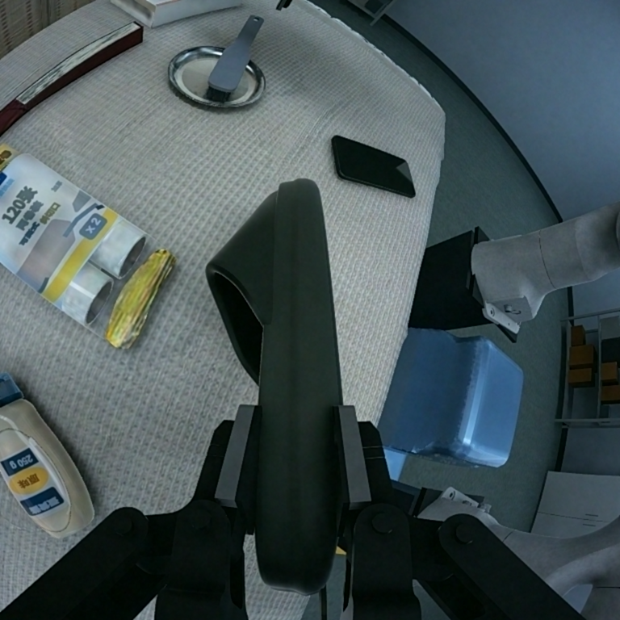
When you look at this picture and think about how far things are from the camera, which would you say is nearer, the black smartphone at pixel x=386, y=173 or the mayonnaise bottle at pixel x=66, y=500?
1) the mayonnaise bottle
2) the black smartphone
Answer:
1) the mayonnaise bottle
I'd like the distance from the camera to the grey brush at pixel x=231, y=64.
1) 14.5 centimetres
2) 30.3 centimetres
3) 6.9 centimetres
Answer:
2) 30.3 centimetres
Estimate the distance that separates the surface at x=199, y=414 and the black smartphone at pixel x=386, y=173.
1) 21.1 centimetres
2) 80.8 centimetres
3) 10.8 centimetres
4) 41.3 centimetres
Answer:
4) 41.3 centimetres
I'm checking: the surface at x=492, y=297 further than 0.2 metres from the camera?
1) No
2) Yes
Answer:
2) Yes
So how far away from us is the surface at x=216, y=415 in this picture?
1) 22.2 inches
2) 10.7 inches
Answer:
2) 10.7 inches
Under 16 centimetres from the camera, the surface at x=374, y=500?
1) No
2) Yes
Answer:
2) Yes
